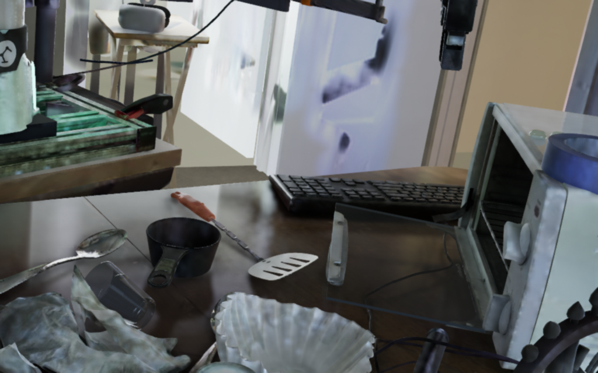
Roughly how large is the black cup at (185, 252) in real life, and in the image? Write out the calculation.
Actual span ≈ 7.2 cm
Endpoints: (149, 253), (215, 252)
Span in pixels = sqrt((215 - 149)^2 + (253 - 252)^2) = 66 px
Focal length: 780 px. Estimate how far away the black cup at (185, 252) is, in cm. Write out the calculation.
Distance from the camera = focal length * actual span / span in pixels = 780 * 7.2 / 66 = 85.1 cm
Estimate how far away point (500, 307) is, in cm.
73.1
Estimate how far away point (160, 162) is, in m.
1.284
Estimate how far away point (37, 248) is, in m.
0.873
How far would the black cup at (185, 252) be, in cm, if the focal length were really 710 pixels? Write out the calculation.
Distance from the camera = focal length * actual span / span in pixels = 710 * 7.2 / 66 = 77.5 cm
